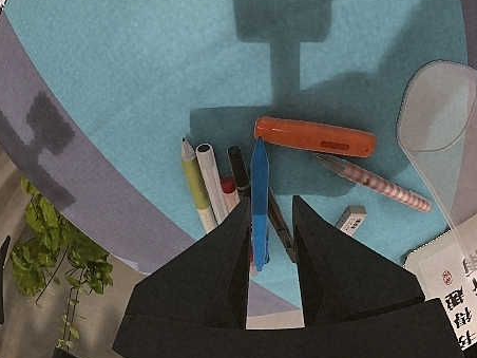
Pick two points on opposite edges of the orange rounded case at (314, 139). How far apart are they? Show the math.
Physical size ≈ 1.5 cm
Edge pixels: (313, 149), (317, 123)
Size in pixels = √((317 - 313)² + (149 - 123)²) = 26 px
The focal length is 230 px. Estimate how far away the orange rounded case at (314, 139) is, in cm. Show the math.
Depth = focal length · physical size / size in pixels = 230 · 1.5 / 26 = 13.3 cm
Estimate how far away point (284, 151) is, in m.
0.145
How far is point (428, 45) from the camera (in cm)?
10.0
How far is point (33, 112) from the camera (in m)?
0.118
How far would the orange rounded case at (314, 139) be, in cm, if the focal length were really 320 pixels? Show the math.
Depth = focal length · physical size / size in pixels = 320 · 1.5 / 26 = 18.5 cm
